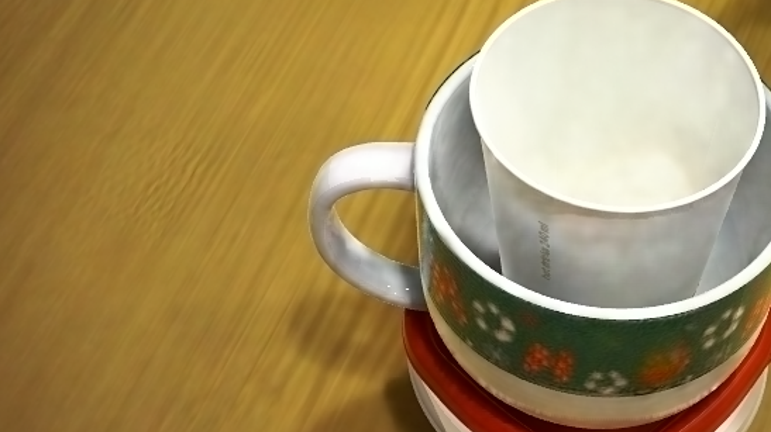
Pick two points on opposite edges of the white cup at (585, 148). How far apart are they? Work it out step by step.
True size ≈ 8.0 cm
Opposite edges: (482, 148), (756, 148)
Size in pixels = 756 − 482 = 274 px
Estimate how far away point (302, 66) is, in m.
0.834
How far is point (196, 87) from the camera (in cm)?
82.3
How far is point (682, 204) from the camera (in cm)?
55.0
